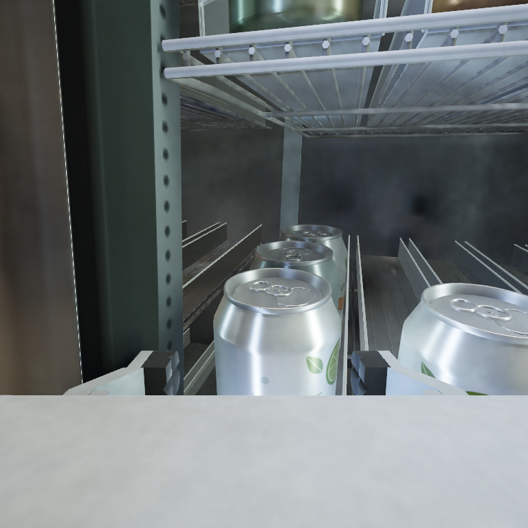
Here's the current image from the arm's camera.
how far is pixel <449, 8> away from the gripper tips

~0.164 m

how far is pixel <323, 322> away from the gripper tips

~0.032 m

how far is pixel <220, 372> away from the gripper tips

~0.032 m

